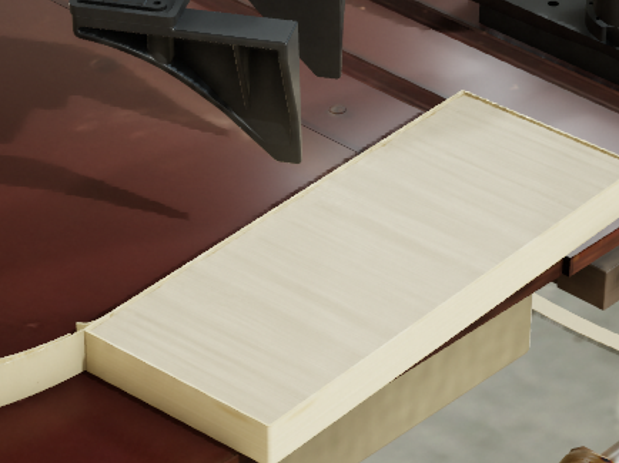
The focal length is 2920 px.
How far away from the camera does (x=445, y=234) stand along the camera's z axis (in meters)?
1.361

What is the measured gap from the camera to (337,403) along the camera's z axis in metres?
1.270

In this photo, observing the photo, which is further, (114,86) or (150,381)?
(114,86)

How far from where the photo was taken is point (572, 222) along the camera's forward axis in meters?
1.377

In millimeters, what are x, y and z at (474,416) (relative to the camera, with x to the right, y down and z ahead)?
(155, 174, 2742)

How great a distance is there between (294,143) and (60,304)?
0.132 m

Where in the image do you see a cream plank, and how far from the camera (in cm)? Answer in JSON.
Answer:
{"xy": [430, 269], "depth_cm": 133.6}

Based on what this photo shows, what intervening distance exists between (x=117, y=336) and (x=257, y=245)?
0.095m

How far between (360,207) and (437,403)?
100 millimetres

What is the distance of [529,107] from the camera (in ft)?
4.916

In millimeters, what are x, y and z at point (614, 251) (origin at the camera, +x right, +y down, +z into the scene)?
(147, 10, 1408)

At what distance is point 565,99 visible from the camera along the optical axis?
4.940 ft

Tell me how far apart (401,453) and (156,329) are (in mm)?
1422

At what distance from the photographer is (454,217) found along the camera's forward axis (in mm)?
1373

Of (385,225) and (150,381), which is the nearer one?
(150,381)

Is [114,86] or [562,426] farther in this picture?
[562,426]

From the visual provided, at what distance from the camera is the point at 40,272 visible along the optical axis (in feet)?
4.491

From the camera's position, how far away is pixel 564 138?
4.700ft
